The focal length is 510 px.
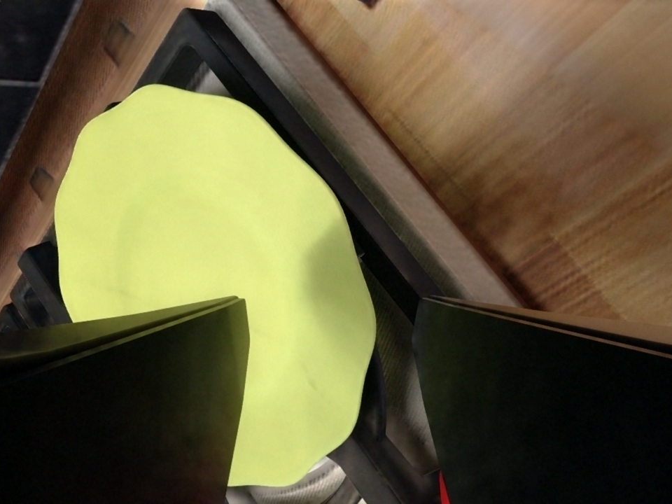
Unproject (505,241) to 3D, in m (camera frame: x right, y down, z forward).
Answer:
(0.040, -0.003, 0.123)

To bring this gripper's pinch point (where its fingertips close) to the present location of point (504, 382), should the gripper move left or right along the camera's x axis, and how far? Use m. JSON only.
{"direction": "right", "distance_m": 0.018}

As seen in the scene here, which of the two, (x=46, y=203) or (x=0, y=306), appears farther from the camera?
(x=0, y=306)

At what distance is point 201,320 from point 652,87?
3.89 inches

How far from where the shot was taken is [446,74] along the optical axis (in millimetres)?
120

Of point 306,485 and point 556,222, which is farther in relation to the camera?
point 306,485

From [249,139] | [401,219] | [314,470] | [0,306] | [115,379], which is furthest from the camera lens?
[0,306]

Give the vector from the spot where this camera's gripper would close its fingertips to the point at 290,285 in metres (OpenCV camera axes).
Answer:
(-0.009, -0.005, 0.017)

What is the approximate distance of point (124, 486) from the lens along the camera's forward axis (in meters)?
0.04

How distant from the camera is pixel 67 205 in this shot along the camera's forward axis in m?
0.13

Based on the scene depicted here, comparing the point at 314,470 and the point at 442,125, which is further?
the point at 314,470

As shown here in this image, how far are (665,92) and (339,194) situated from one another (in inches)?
2.65

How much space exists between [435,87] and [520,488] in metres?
0.09

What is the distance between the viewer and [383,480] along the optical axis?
0.12 metres

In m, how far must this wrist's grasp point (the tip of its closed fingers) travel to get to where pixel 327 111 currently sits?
0.06

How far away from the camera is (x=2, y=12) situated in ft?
0.49

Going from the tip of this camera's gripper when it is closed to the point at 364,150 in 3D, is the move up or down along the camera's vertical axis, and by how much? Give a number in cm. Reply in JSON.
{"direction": "up", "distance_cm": 3.6}

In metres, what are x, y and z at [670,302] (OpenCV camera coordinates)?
(0.070, 0.011, 0.111)

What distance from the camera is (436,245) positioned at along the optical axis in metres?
0.12

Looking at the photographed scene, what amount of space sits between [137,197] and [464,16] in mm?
86

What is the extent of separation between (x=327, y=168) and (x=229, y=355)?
0.06 metres

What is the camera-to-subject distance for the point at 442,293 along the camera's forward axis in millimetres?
120

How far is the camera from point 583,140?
0.11m

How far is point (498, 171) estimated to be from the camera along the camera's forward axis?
120 mm

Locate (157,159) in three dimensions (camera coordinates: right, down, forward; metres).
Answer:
(-0.040, -0.021, 0.114)

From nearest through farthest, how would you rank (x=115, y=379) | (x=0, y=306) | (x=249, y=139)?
1. (x=115, y=379)
2. (x=249, y=139)
3. (x=0, y=306)

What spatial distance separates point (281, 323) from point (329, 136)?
4.6cm
